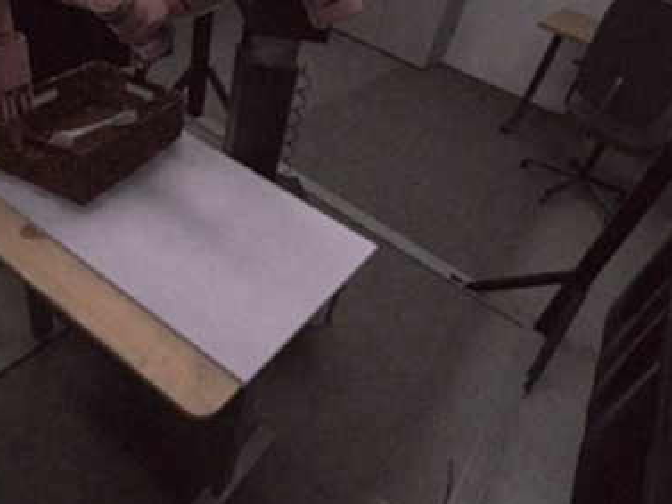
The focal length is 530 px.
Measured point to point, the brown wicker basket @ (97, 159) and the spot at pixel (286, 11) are 20 inches apart.
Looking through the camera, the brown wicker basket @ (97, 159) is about 41 inches away.
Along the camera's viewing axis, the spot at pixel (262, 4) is 42 inches out.
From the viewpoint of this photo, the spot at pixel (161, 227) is 44 inches away.
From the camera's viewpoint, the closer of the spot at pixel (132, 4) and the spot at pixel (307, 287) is the spot at pixel (132, 4).
